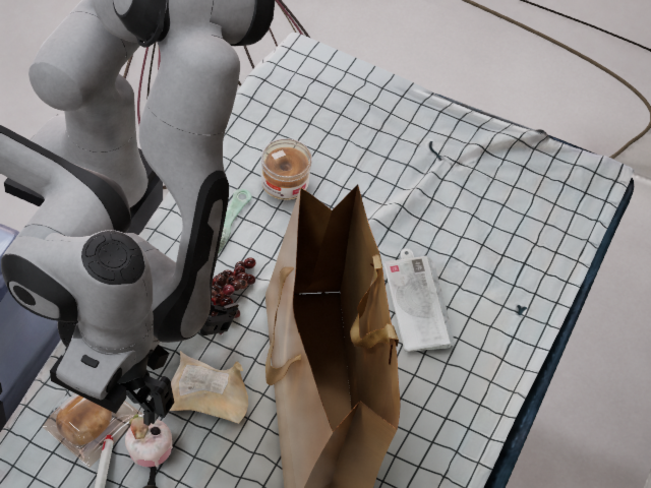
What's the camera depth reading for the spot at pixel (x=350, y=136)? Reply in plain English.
8.8 ft or so.

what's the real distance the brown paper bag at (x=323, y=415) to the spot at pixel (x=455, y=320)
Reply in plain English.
Estimated: 1.6 ft.

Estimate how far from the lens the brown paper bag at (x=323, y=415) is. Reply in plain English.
Roughly 6.8 ft.

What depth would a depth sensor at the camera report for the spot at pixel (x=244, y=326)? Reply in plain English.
I'd estimate 8.0 ft.

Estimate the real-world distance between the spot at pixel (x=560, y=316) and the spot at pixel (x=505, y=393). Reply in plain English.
About 0.6 ft.

